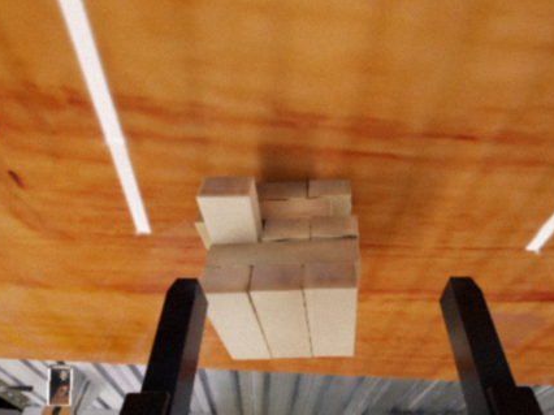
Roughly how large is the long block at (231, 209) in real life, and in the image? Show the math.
True size ≈ 2.8 cm
Edge pixels: (200, 211), (259, 208)
Size in the image = √((259 - 200)² + (211 - 208)²) = 59 px
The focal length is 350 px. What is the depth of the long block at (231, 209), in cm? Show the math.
Depth = focal length · true size / size in the image = 350 · 2.8 / 59 = 16.6 cm
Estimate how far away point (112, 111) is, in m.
0.173
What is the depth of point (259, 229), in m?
0.179
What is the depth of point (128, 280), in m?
0.282
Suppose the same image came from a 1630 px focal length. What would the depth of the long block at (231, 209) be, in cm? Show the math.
Depth = focal length · true size / size in the image = 1630 · 2.8 / 59 = 77.4 cm
